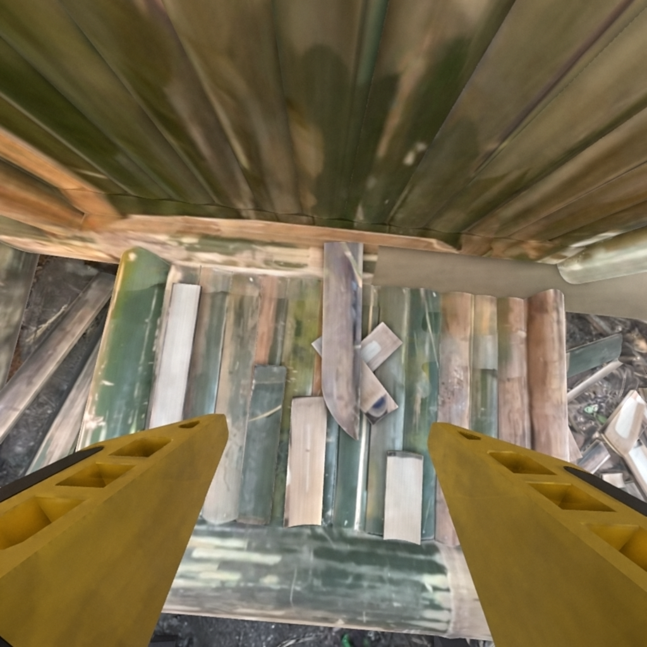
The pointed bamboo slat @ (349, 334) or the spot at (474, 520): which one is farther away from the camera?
the pointed bamboo slat @ (349, 334)

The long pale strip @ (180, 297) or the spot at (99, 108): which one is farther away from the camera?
the long pale strip @ (180, 297)

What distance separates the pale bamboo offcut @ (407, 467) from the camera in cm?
30.5 centimeters

